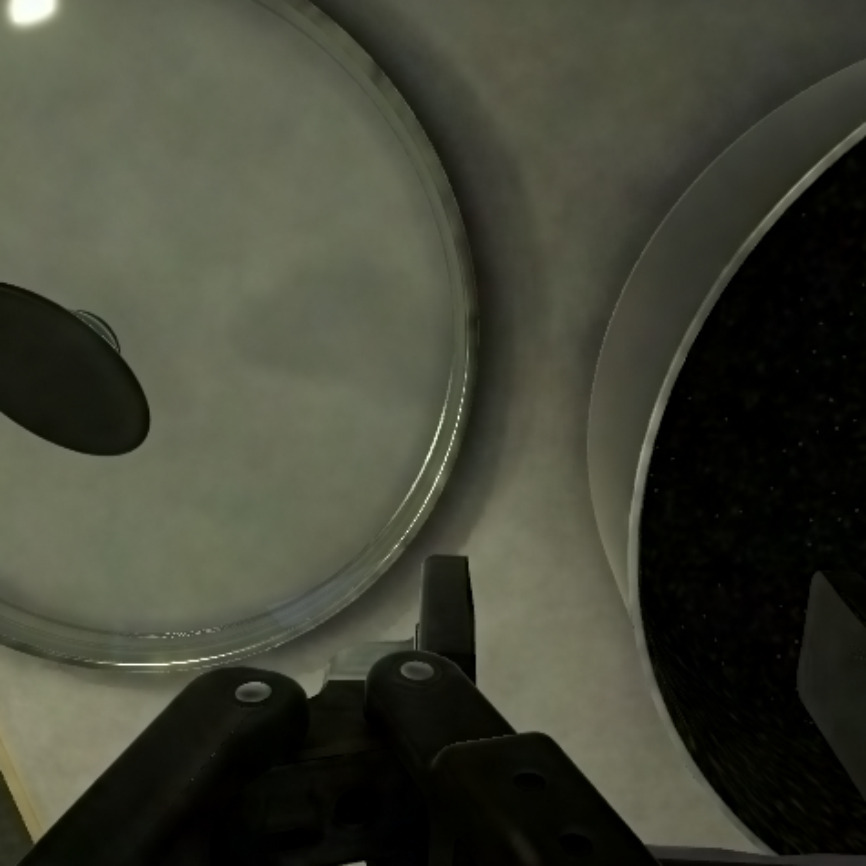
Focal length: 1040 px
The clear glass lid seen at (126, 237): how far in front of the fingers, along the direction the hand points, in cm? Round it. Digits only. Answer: 14
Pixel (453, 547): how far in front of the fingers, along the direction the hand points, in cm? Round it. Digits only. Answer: 18
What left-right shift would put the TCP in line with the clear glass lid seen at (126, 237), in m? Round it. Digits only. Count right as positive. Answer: -0.12
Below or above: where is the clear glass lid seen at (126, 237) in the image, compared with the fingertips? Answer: above
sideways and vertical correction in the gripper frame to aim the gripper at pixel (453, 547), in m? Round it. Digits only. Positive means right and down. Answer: -0.03, 0.06
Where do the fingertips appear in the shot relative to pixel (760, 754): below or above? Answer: above
